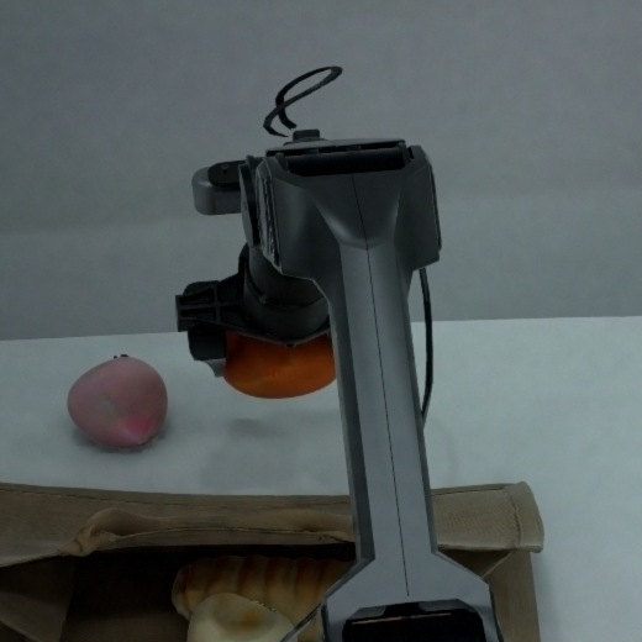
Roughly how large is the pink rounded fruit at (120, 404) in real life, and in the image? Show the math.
True size ≈ 6.5 cm
Opposite edges: (81, 431), (161, 378)
Size in pixels = √((161 − 81)² + (431 − 378)²) = 96 px
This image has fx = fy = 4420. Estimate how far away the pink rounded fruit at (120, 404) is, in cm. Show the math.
Depth = focal length × true size / size in pixels = 4420 × 6.5 / 96 = 299.3 cm
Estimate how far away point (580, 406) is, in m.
3.046
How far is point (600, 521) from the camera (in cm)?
292.5
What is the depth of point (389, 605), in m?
2.423
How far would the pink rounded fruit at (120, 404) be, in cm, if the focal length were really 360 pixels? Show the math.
Depth = focal length × true size / size in pixels = 360 × 6.5 / 96 = 24.4 cm
